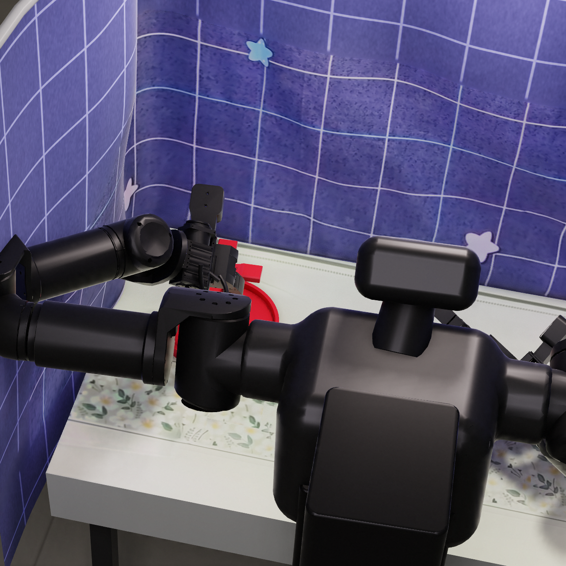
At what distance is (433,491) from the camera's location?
5.372 feet

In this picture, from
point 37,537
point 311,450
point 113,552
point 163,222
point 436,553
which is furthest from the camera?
point 37,537

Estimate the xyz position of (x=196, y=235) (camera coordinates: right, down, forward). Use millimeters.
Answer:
(-122, -67, 2203)

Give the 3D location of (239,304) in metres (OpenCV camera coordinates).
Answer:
(-0.053, 0.027, 1.924)

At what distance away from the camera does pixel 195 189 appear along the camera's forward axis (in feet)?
7.533

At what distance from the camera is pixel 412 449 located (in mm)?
1675

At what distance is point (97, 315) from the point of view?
194.4 cm

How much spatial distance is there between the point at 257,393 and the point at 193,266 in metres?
0.321

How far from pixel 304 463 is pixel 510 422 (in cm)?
25.7

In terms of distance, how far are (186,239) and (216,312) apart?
0.321 meters

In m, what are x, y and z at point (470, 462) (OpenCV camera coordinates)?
(0.217, 0.207, 1.800)

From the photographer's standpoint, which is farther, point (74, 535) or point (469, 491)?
point (74, 535)

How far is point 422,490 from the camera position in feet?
5.373

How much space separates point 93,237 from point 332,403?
538 millimetres

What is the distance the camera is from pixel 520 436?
189.3 cm

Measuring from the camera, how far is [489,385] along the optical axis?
185.7 cm

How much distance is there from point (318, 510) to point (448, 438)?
0.175 m

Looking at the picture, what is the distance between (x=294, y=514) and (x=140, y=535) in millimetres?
1327

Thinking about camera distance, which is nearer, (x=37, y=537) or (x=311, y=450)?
(x=311, y=450)

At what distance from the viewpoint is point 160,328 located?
191.3 cm

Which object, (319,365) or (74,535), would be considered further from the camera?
(74,535)

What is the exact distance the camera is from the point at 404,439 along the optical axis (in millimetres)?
1684

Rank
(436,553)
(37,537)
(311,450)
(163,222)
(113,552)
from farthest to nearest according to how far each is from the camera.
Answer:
(37,537), (113,552), (163,222), (311,450), (436,553)
